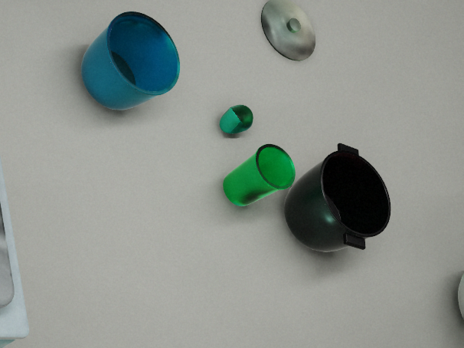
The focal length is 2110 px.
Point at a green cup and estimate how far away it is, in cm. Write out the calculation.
Position in the image: (242, 185)
Edges: (223, 188), (291, 159)
Size in the image = sqrt((291 - 223)**2 + (188 - 159)**2) = 74 px
Real size ~ 9.2 cm
Distance from the camera = focal length * real size / size in the image = 2110 * 9.2 / 74 = 262.3 cm
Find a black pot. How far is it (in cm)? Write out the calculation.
Position in the image: (348, 218)
Edges: (300, 241), (378, 172)
Size in the image = sqrt((378 - 300)**2 + (241 - 172)**2) = 104 px
Real size ~ 13.6 cm
Distance from the camera = focal length * real size / size in the image = 2110 * 13.6 / 104 = 275.9 cm
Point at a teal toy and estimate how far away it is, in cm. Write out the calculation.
Position in the image: (236, 114)
Edges: (219, 123), (252, 115)
Size in the image = sqrt((252 - 219)**2 + (123 - 115)**2) = 34 px
Real size ~ 4.3 cm
Distance from the camera = focal length * real size / size in the image = 2110 * 4.3 / 34 = 266.9 cm
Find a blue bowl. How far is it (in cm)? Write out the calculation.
Position in the image: (139, 41)
Edges: (83, 83), (171, 39)
Size in the image = sqrt((171 - 83)**2 + (83 - 39)**2) = 98 px
Real size ~ 12.0 cm
Distance from the camera = focal length * real size / size in the image = 2110 * 12.0 / 98 = 258.4 cm
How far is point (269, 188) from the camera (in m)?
2.565
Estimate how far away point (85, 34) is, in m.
2.574
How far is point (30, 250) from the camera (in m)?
2.395
